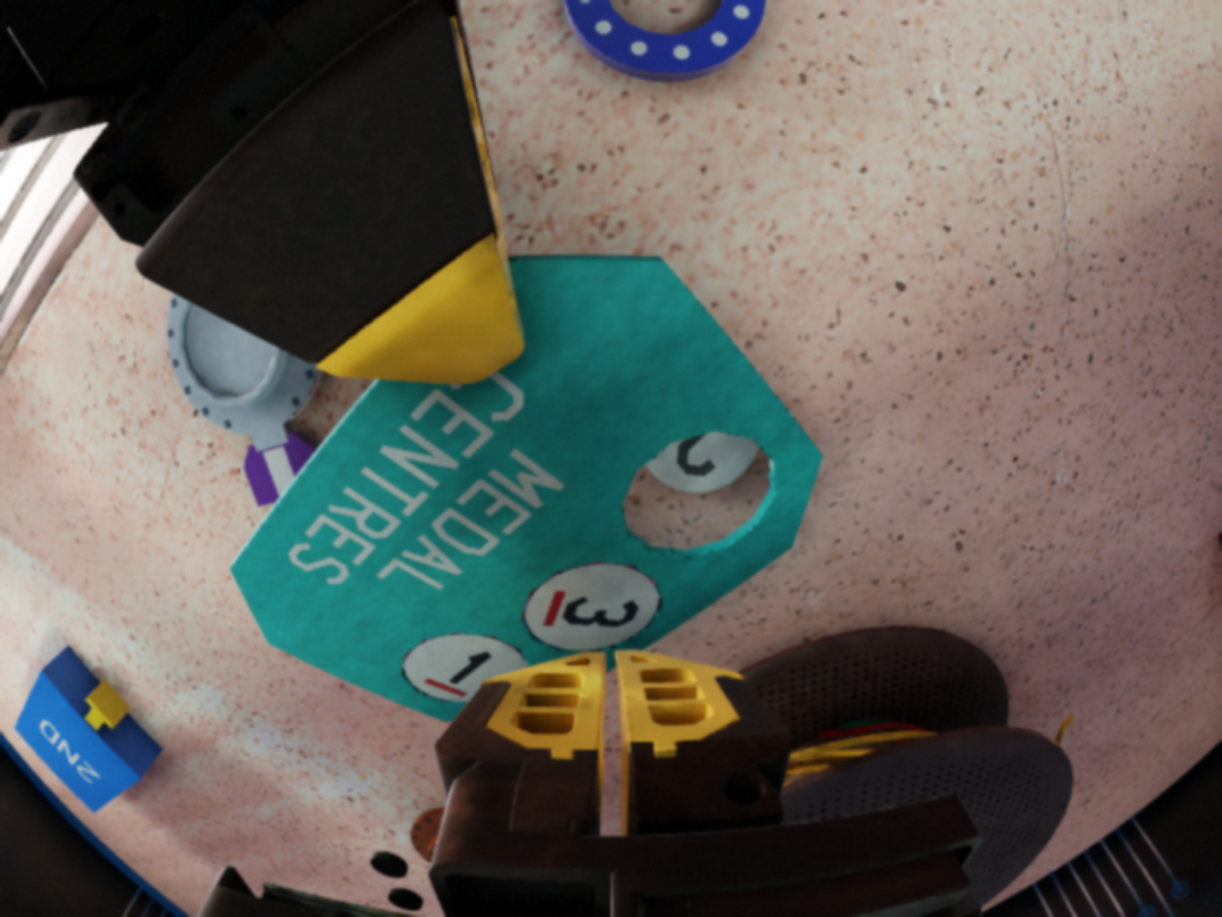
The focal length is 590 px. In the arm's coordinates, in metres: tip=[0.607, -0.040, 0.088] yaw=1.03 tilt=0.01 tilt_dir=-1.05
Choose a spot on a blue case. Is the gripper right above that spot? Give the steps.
Blue case: at (88, 752)
Where the gripper would land: (615, 607)
Gap right in the image ≈ -0.321 m
Gap up in the image ≈ -0.146 m
Image right, in the arm's axes = (cos(yaw), sin(yaw)) = (cos(1.03), sin(1.03)) = (0.515, 0.857)
Image up, in the arm's axes = (-sin(yaw), cos(yaw)) = (-0.857, 0.515)
Move = gap right × image right + gap up × image up = -0.321 × (0.515, 0.857) + (-0.146) × (-0.857, 0.515) = (-0.040, -0.350) m
Target = tip + move = (0.607, -0.040) + (-0.040, -0.350) = (0.567, -0.390) m
Distance to move = √((-0.040)² + (-0.350)²) = 0.352 m
Lined up (within 0.02 m)? 0.352 ≥ 0.02, so no
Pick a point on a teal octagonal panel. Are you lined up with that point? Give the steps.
Teal octagonal panel: at (331, 583)
Where the gripper would land: (615, 607)
Gap right in the image ≈ -0.078 m
Gap up in the image ≈ 0.017 m
Image right, in the arm's axes = (cos(yaw), sin(yaw)) = (cos(1.03), sin(1.03)) = (0.515, 0.857)
Image up, in the arm's axes = (-sin(yaw), cos(yaw)) = (-0.857, 0.515)
Move = gap right × image right + gap up × image up = -0.078 × (0.515, 0.857) + 0.017 × (-0.857, 0.515) = (-0.055, -0.058) m
Target = tip + move = (0.607, -0.040) + (-0.055, -0.058) = (0.552, -0.098) m
Distance to move = √((-0.055)² + (-0.058)²) = 0.080 m
Lined up (within 0.02 m)? 0.080 ≥ 0.02, so no
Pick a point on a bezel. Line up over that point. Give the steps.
Bezel: at (603, 26)
Where the gripper would land: (615, 607)
Gap right in the image ≈ -0.004 m
Gap up in the image ≈ 0.171 m
Image right, in the arm's axes = (cos(yaw), sin(yaw)) = (cos(1.03), sin(1.03)) = (0.515, 0.857)
Image up, in the arm's axes = (-sin(yaw), cos(yaw)) = (-0.857, 0.515)
Move = gap right × image right + gap up × image up = -0.004 × (0.515, 0.857) + 0.171 × (-0.857, 0.515) = (-0.149, 0.085) m
Target = tip + move = (0.607, -0.040) + (-0.149, 0.085) = (0.458, 0.045) m
Distance to move = √((-0.149)² + 0.085²) = 0.172 m
Lined up before the move (within 0.02 m)? 0.172 ≥ 0.02, so no
